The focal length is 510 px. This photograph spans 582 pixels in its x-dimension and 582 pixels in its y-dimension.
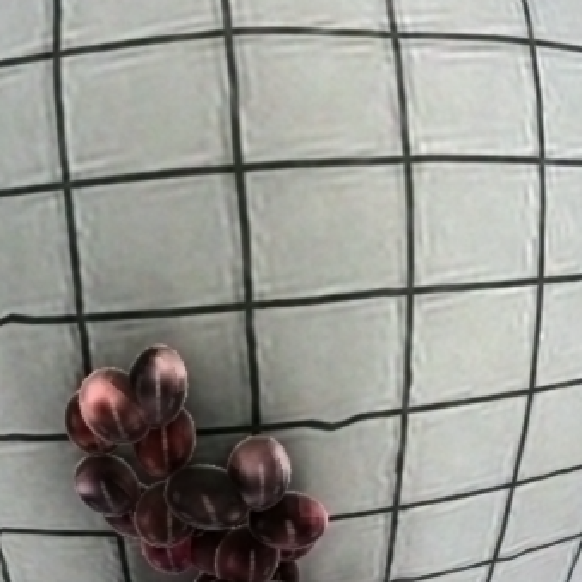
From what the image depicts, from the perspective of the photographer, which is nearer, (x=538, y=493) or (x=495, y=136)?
(x=495, y=136)

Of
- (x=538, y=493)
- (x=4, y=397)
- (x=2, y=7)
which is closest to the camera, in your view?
(x=2, y=7)

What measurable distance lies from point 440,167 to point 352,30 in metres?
0.046

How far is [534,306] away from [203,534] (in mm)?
127

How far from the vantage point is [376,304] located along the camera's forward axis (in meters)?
0.147

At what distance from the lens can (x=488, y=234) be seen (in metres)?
0.147

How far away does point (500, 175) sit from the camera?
142 mm

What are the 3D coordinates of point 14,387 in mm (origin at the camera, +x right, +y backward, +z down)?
(-82, -135, 29)

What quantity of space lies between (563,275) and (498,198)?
0.037m

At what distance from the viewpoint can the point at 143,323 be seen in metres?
0.137

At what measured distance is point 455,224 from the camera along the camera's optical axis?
0.145m

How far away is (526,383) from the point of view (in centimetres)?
16.0

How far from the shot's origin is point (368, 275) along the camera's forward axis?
145mm

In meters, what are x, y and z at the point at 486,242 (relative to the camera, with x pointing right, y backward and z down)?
(0.060, -0.147, -0.014)

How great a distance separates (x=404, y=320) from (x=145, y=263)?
0.077 meters

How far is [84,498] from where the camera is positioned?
124 mm

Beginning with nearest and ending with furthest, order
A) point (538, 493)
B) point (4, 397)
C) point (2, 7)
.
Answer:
point (2, 7)
point (4, 397)
point (538, 493)

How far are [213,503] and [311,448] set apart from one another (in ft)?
0.146

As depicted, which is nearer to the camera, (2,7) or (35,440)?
(2,7)

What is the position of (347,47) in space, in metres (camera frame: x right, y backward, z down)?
(0.018, -0.131, -0.067)

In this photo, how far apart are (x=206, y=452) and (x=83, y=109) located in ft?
0.348

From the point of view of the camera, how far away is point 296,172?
135mm
